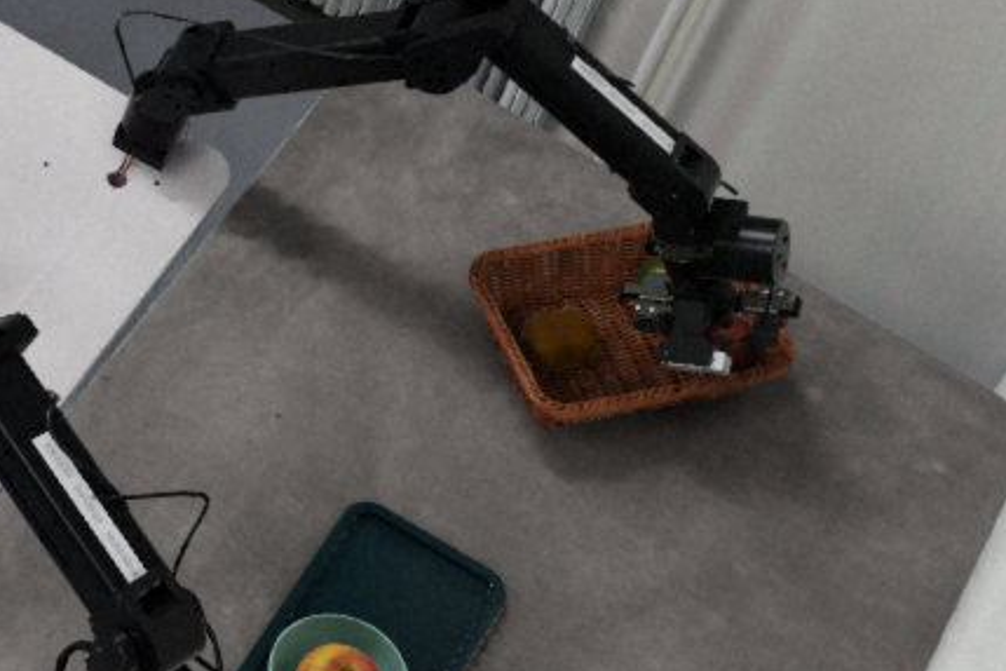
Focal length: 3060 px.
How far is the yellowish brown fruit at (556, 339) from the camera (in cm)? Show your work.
Physical span ≈ 7.0 cm
Endpoints: (523, 348), (595, 330)
Apparent span = √((595 - 523)² + (348 - 330)²) = 74 px
Depth = focal length × physical span / apparent span = 3060 × 7.0 / 74 = 289.5 cm
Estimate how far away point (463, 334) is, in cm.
290.6
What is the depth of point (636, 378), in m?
2.92
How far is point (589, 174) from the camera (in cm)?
308.7
